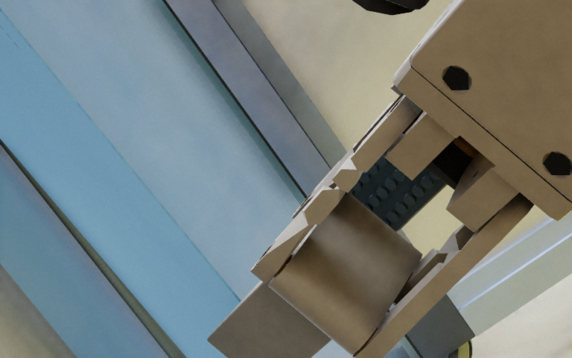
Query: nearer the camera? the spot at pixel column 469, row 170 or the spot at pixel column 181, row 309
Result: the spot at pixel column 469, row 170
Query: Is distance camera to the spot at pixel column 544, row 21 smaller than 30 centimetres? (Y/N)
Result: Y
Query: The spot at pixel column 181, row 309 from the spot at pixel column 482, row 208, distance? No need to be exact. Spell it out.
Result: eighteen centimetres
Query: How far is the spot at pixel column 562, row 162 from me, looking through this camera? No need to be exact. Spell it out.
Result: twenty-four centimetres
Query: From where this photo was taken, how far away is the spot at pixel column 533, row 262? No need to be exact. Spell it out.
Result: forty-three centimetres
